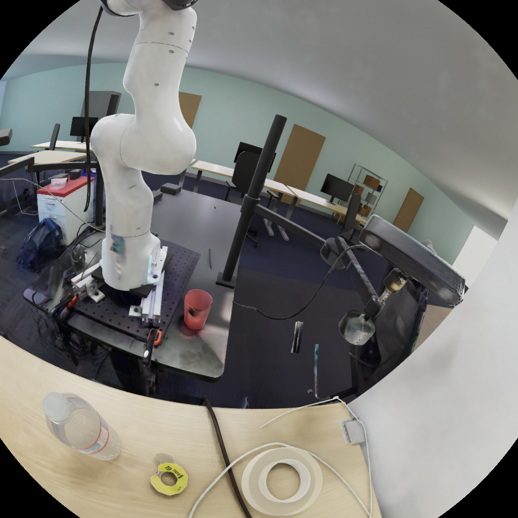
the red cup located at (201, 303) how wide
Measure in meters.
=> 0.061
